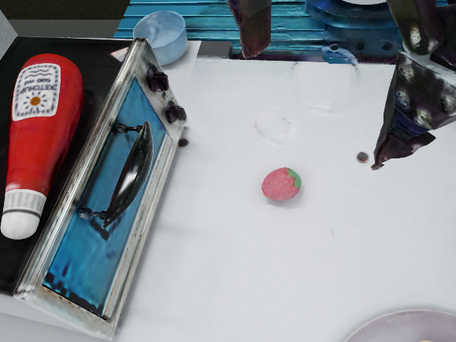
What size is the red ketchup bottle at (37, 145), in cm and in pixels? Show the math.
Physical span ≈ 22.3 cm
Edge pixels: (19, 239), (56, 54)
Span in pixels = √((56 − 19)² + (239 − 54)²) = 189 px
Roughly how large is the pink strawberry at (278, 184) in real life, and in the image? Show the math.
Physical span ≈ 5.9 cm
Edge pixels: (261, 184), (300, 184)
Span in pixels = 300 − 261 = 39 px
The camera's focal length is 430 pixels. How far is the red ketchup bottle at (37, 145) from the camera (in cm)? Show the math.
Depth = focal length × physical span / span in pixels = 430 × 22.3 / 189 = 50.7 cm
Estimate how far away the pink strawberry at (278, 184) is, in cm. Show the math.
Depth = focal length × physical span / span in pixels = 430 × 5.9 / 39 = 65.1 cm
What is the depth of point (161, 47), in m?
0.844
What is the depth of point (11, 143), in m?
0.482
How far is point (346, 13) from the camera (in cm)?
75.5
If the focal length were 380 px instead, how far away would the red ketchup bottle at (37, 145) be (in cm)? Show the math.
Depth = focal length × physical span / span in pixels = 380 × 22.3 / 189 = 44.8 cm
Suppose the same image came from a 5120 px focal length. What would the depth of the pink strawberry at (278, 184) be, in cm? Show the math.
Depth = focal length × physical span / span in pixels = 5120 × 5.9 / 39 = 774.6 cm
